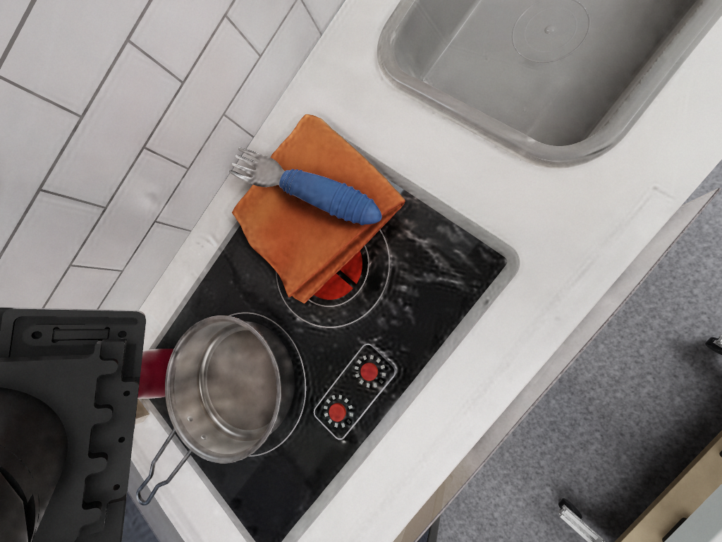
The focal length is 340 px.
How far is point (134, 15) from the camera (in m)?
0.18
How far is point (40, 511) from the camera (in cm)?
9.8
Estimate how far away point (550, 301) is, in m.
0.20
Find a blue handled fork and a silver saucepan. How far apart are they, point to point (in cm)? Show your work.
Blue handled fork: at (328, 195), depth ≈ 22.6 cm
Silver saucepan: at (252, 379), depth ≈ 25.7 cm
Gap across the image ≈ 14.8 cm
Depth gap = 25.7 - 22.6 = 3.1 cm
Distance = √(gap across the image² + depth gap²) = √(14.8² + 3.1²) = 15.1 cm
